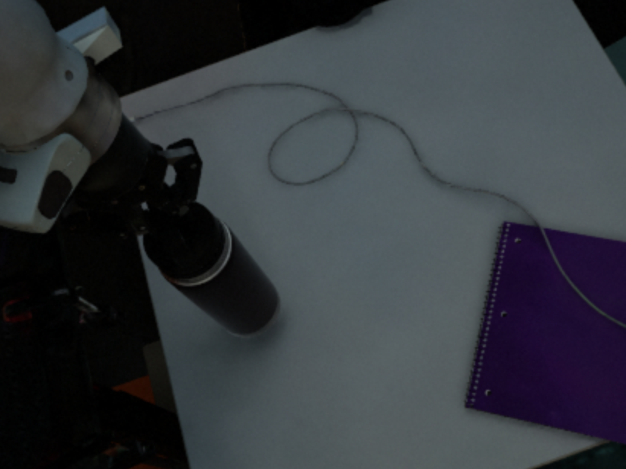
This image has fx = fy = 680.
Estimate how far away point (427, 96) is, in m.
1.043
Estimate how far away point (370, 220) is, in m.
0.979
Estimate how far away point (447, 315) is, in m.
0.912
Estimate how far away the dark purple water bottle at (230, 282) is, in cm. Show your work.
Real size ≈ 8.4 cm
Opposite edges: (201, 310), (255, 260)
Apparent size = √((255 - 201)² + (310 - 260)²) = 74 px
Depth = focal length · real size / apparent size = 680 · 8.4 / 74 = 77.2 cm
